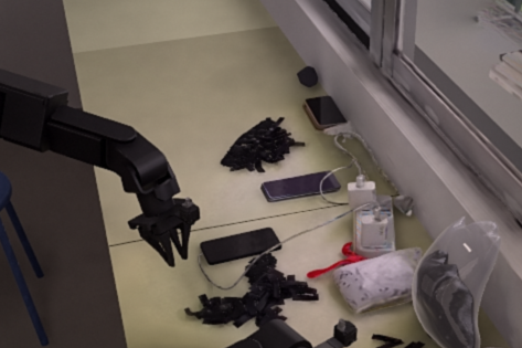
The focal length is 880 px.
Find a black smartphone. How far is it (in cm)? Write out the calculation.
Position in the image: (226, 246)
Opposite edges: (204, 254), (277, 237)
Apparent size = sqrt((277 - 204)**2 + (254 - 237)**2) = 75 px
Physical size ~ 15.0 cm
Distance from the camera = focal length * physical size / apparent size = 880 * 15.0 / 75 = 176.0 cm
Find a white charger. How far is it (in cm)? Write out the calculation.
Position in the image: (376, 238)
Opposite edges: (374, 208), (374, 246)
Apparent size = 246 - 208 = 38 px
Physical size ~ 7.4 cm
Distance from the camera = focal length * physical size / apparent size = 880 * 7.4 / 38 = 171.4 cm
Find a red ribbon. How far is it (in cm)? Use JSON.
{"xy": [354, 259], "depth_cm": 166.1}
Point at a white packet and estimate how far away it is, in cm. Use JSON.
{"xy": [366, 284], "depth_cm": 155.8}
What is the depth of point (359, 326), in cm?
152.7
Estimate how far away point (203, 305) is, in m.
1.57
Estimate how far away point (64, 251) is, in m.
3.00
